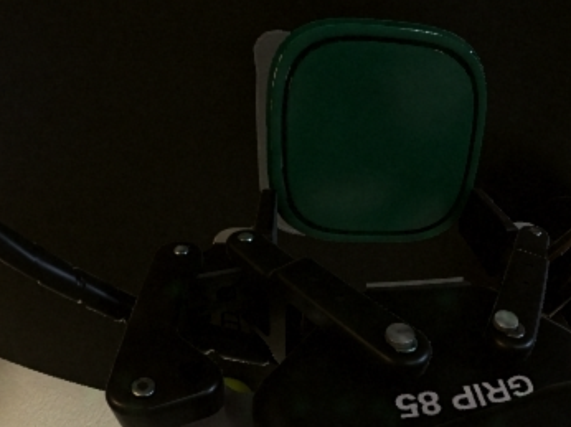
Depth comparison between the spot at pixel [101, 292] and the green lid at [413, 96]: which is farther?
the green lid at [413, 96]
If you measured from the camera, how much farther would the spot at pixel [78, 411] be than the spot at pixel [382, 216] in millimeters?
223 mm
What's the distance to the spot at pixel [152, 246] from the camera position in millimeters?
299 mm
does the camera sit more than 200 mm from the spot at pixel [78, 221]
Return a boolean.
true
